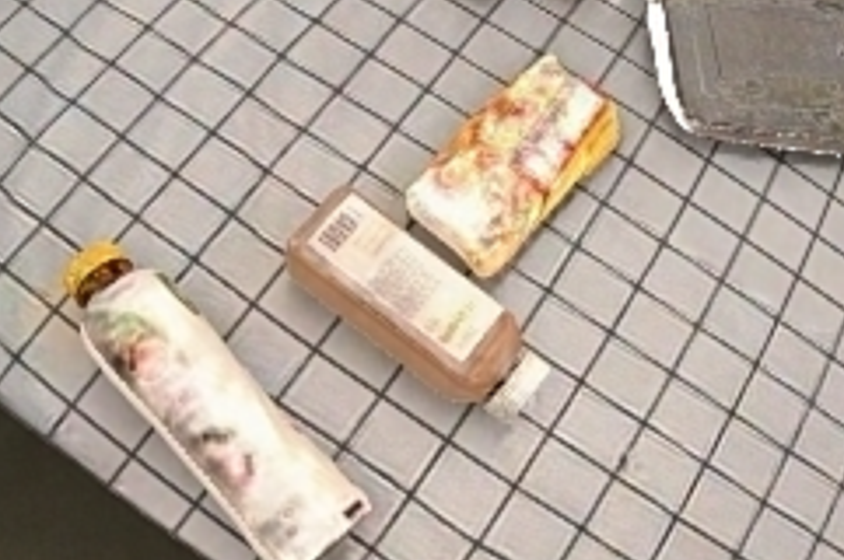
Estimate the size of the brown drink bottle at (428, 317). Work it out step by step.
Real size ≈ 13.6 cm
Edges: (306, 220), (500, 374)
Size in pixels = sqrt((500 - 306)^2 + (374 - 220)^2) = 248 px
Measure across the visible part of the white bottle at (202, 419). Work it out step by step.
Real size ≈ 5.7 cm
Edges: (172, 447), (251, 376)
Size in pixels = sqrt((251 - 172)^2 + (447 - 376)^2) = 106 px
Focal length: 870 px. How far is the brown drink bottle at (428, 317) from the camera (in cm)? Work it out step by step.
Depth = focal length * real size / size in pixels = 870 * 13.6 / 248 = 47.7 cm
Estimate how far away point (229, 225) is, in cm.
54.1
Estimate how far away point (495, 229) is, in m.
0.514
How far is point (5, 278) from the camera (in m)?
0.518
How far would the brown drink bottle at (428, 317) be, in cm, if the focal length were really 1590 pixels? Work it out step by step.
Depth = focal length * real size / size in pixels = 1590 * 13.6 / 248 = 87.2 cm
